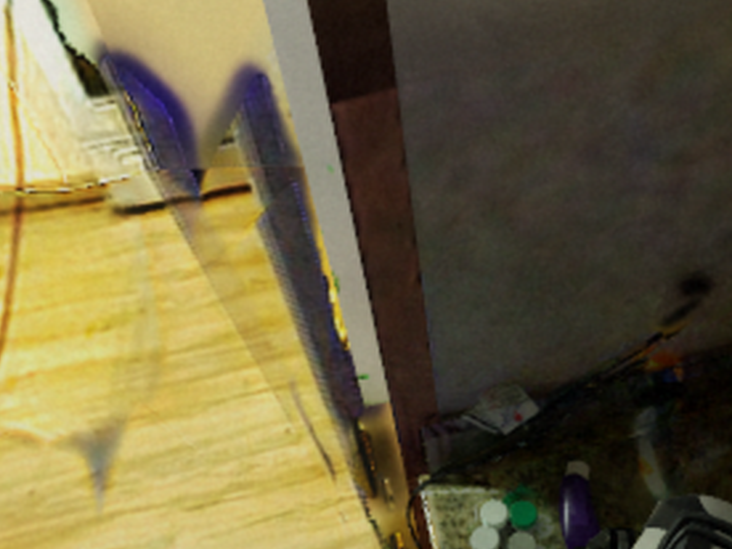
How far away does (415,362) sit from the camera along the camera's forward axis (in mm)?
707

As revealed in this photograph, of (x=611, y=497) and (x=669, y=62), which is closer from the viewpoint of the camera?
(x=669, y=62)

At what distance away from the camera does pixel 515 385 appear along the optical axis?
760 mm

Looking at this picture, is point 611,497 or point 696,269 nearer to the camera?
point 696,269

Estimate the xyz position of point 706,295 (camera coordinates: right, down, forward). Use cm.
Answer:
(36.1, 2.2, 70.7)

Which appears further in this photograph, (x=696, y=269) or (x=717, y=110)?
(x=696, y=269)

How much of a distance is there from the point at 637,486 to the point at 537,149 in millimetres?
458

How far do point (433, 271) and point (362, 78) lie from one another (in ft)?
0.639

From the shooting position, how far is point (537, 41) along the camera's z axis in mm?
495

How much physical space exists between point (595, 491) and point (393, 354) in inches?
12.41

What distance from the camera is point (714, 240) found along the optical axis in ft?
2.141

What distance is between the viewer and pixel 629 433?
0.832m

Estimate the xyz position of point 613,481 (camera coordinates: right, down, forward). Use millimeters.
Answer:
(295, 246, 800)

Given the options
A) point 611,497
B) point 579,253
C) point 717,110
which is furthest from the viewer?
point 611,497

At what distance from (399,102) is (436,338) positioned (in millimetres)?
257

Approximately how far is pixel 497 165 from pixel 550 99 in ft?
0.217

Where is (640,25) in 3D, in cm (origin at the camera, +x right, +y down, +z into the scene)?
(19.8, -17.9, 49.5)

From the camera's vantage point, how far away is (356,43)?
482 millimetres

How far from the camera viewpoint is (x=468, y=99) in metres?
0.519

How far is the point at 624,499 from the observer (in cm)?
78.1

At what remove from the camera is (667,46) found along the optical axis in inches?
20.03

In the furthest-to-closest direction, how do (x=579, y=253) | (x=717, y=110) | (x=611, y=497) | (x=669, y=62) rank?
(x=611, y=497) > (x=579, y=253) > (x=717, y=110) > (x=669, y=62)

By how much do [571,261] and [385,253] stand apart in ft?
0.582
